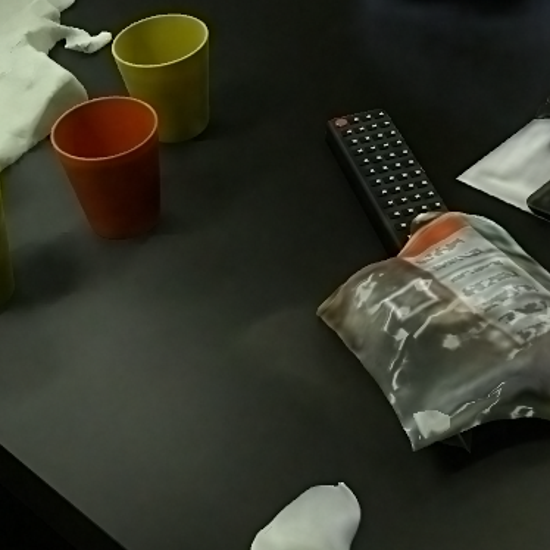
The black remote control at (374, 134) lies at roughly 107.6 cm from the camera.
The clear plastic bag at (434, 359) appears at a camera distance of 84.5 cm.
Point (362, 52) is at a depth of 120.4 cm.
From the viewpoint of this photo, point (533, 152) is 105.7 cm away.
The orange cup at (119, 156) appears at a camera distance of 97.7 cm.
From where the picture was taken, point (199, 472) is about 84.7 cm away.
As the crow flies, the clear plastic bag at (434, 359) to point (533, 152) is 27.7 cm.
The distance separating the orange cup at (119, 156) and the black remote control at (374, 134) is roughly 21.5 cm.
